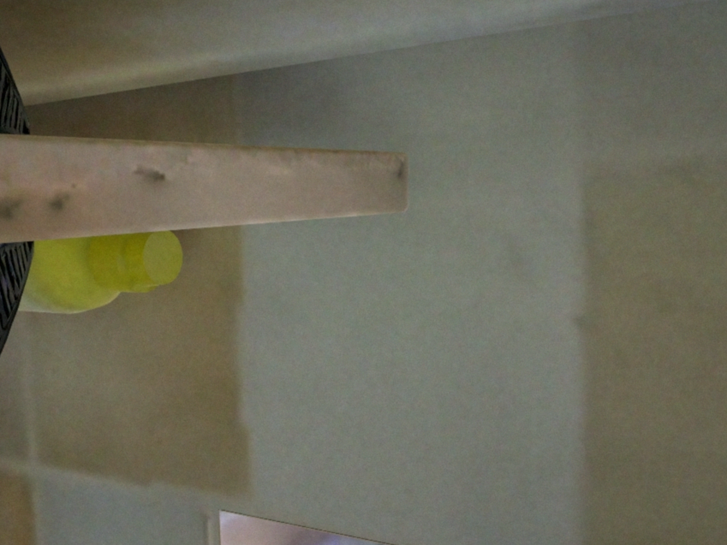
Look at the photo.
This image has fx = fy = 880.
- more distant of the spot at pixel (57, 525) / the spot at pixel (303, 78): The spot at pixel (57, 525).
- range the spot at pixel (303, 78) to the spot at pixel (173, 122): 7.6 cm.
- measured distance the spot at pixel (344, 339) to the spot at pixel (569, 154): 11.9 cm.
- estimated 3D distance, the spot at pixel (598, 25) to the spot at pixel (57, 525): 37.2 cm.
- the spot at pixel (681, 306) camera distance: 29.4 cm.
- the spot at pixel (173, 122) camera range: 40.7 cm.
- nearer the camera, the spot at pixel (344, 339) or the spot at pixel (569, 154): The spot at pixel (569, 154).
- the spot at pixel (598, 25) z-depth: 30.2 cm.
